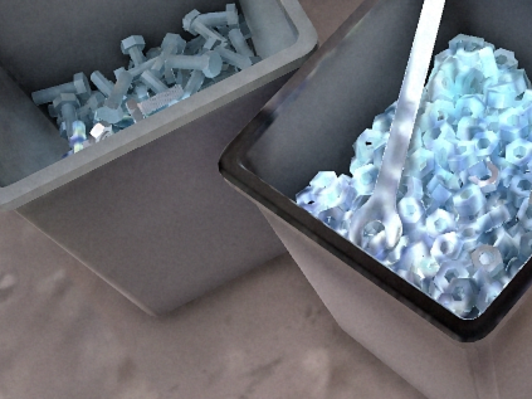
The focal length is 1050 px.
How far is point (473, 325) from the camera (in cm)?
30.0
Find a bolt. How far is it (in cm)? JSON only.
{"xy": [111, 106], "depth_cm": 44.1}
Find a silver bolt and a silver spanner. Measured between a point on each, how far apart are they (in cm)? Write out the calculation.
Silver bolt: pixel (170, 92), depth ~ 44.6 cm
Silver spanner: pixel (416, 76), depth ~ 36.8 cm
Gap across the image ~ 10.5 cm
Depth gap = 44.6 - 36.8 = 7.8 cm
Total distance = sqrt(gap across the image**2 + depth gap**2) = sqrt(10.5**2 + 7.8**2) = 13.1 cm
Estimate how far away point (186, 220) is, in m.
0.42
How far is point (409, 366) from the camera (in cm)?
40.6
